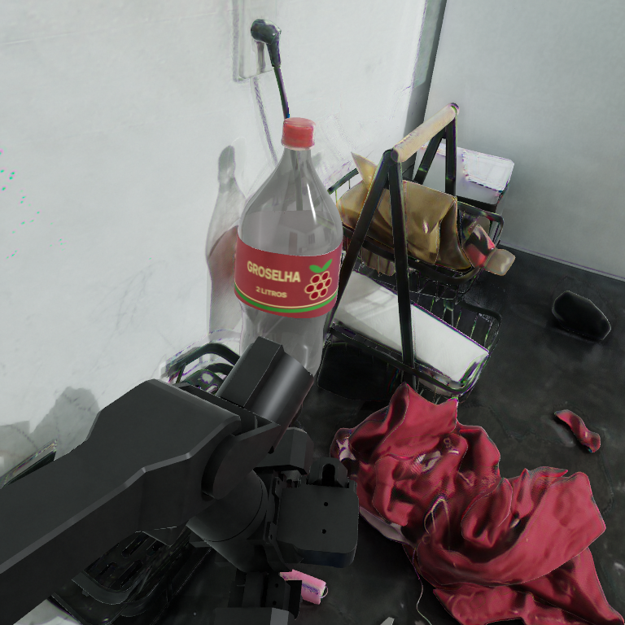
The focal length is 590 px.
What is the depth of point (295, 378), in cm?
41.5
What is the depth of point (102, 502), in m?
0.259
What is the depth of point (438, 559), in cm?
52.1
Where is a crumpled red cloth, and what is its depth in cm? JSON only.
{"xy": [522, 557], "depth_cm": 50.3}
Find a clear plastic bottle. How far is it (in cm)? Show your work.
Location: (303, 259)
Edges: (236, 255), (340, 266)
Apparent size = √((340 − 236)² + (266 − 255)²) = 105 px
Actual size ≈ 11.5 cm
Depth = focal length × actual size / apparent size = 590 × 11.5 / 105 = 64.6 cm
